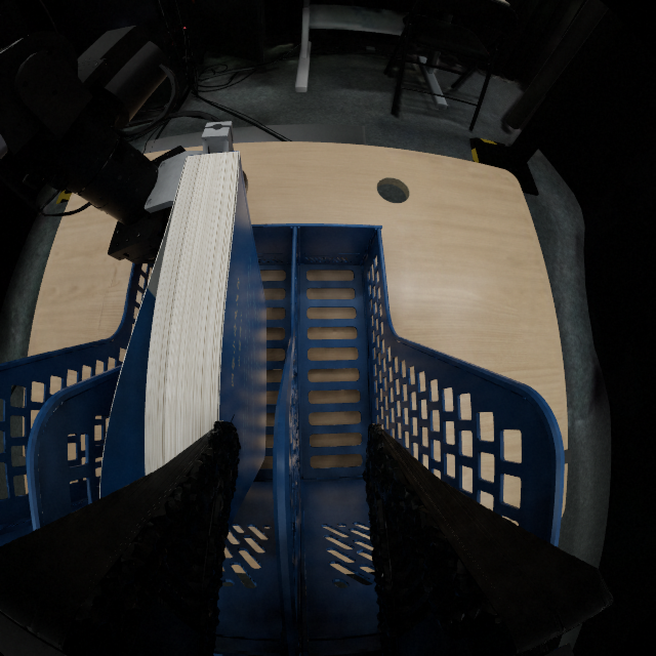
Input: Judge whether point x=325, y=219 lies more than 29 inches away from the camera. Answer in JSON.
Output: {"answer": false}
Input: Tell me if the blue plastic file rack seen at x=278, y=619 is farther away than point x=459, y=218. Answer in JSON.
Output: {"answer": false}
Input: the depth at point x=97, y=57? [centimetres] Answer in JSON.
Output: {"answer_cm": 11.8}
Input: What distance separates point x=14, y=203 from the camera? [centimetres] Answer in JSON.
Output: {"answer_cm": 73.1}
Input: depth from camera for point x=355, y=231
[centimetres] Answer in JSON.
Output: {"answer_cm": 30.5}
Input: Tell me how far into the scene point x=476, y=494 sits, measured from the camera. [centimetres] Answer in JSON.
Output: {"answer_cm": 11.8}
